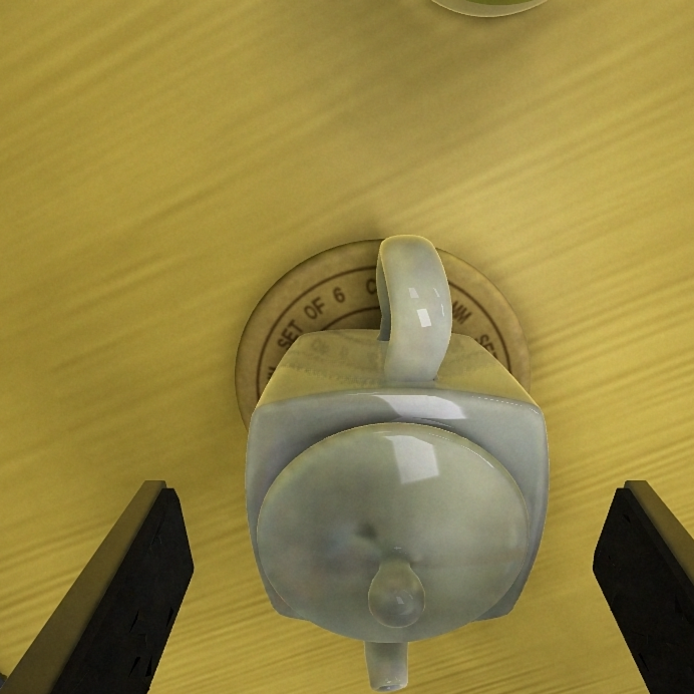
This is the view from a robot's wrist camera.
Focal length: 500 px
Measure how far the spot at [199, 376] is from the gripper's fingertips. I need it in m.
0.096 m

Measure how far the spot at [24, 602] is from the gripper's fingertips. I need it in m.
0.193 m

Measure how far the spot at [216, 80] is from the gripper's fingertips. I need it in m.
0.125 m

